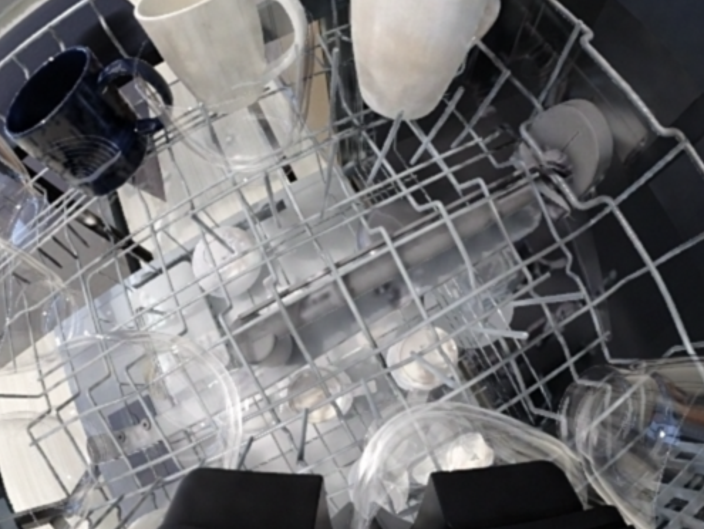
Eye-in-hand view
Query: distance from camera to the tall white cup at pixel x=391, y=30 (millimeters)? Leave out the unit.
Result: 196
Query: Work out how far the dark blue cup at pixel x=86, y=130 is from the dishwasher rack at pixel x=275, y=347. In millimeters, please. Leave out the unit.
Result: 202
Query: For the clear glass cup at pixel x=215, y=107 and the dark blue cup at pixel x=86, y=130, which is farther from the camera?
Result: dark blue cup
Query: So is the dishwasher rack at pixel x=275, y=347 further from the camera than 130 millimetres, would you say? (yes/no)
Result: yes
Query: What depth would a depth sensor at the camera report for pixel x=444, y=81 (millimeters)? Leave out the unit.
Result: 239
